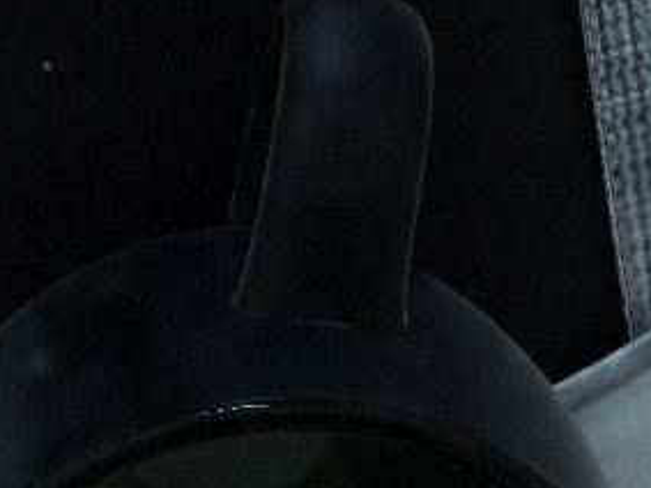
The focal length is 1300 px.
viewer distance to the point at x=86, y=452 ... 131 millimeters.
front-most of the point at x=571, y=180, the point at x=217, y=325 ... The point at x=217, y=325.
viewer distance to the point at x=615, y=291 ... 248 millimeters.
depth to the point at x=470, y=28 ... 237 millimeters.
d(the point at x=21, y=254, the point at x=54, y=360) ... 85 millimeters.
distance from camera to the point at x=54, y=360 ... 153 millimeters.
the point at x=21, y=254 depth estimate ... 234 millimeters.
